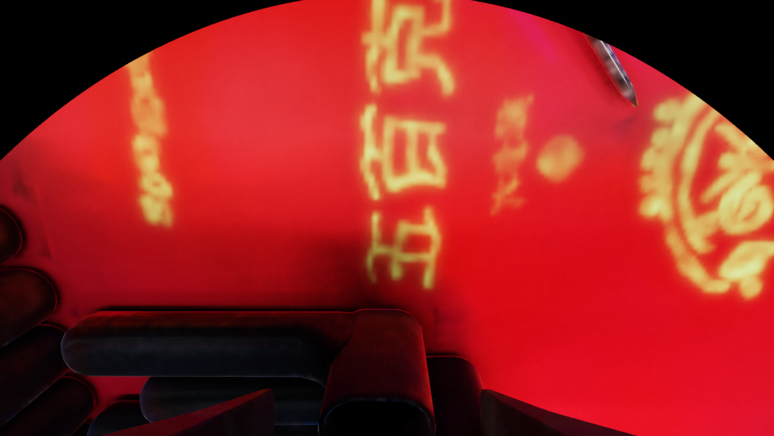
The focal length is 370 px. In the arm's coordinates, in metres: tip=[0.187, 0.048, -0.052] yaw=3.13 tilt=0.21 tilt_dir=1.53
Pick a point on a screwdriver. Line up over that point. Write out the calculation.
Screwdriver: pixel (606, 51)
Going straight down, the gripper lands at: (379, 343)
Error right in the image ~ 0.069 m
Error up in the image ~ 0.106 m
Image right, in the arm's axes = (cos(yaw), sin(yaw)) = (cos(3.13), sin(3.13)) = (-1.000, 0.012)
Image up, in the arm's axes = (-sin(yaw), cos(yaw)) = (-0.012, -1.000)
Move = error right * image right + error up * image up = 0.069 * (-1.000, 0.012) + 0.106 * (-0.012, -1.000) = (-0.070, -0.105) m
Target = tip + move = (0.187, 0.048) + (-0.070, -0.105) = (0.117, -0.057) m
Distance to move = sqrt((-0.070)**2 + (-0.105)**2) = 0.126 m
Lined up already (within 0.02 m)? 0.126 >= 0.02, so no
